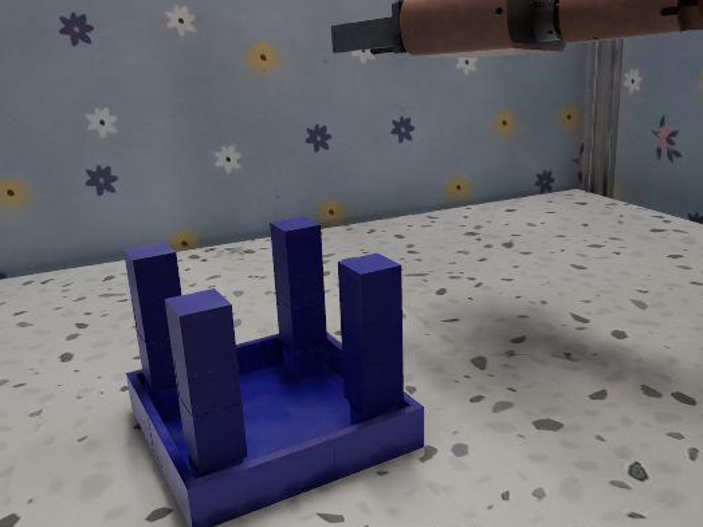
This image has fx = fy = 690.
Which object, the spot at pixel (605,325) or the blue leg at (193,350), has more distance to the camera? The spot at pixel (605,325)
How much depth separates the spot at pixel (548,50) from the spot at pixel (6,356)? Approx. 8.5 centimetres
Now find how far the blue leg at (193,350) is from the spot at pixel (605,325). Approx. 42.0 centimetres
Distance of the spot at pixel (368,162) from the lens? Approx. 99.9 centimetres
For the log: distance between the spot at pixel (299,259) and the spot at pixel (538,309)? Approx. 28.1 centimetres
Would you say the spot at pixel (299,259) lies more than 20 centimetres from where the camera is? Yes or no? Yes
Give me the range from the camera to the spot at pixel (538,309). Approx. 68.4 centimetres
